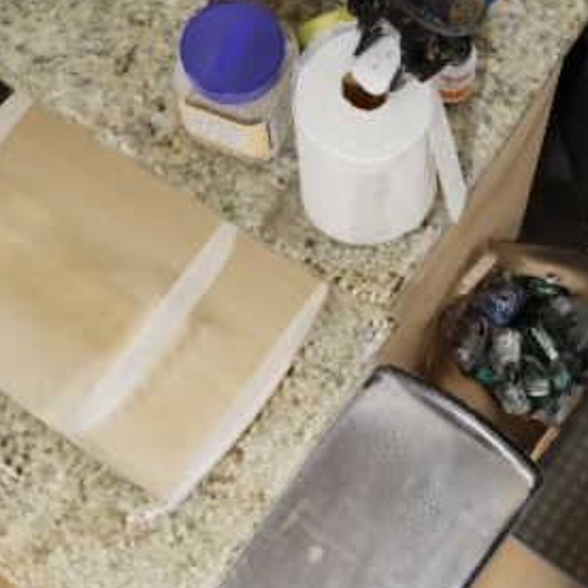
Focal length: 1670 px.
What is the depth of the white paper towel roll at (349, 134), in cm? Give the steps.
Actual span ≈ 15.1 cm
Edges: (298, 148), (444, 111)
Span in the image = sqrt((444 - 298)^2 + (148 - 111)^2) = 151 px
Depth = focal length * actual span / span in the image = 1670 * 15.1 / 151 = 167.0 cm
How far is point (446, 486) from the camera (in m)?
2.105
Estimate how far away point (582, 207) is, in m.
2.810
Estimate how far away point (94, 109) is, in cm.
195.7
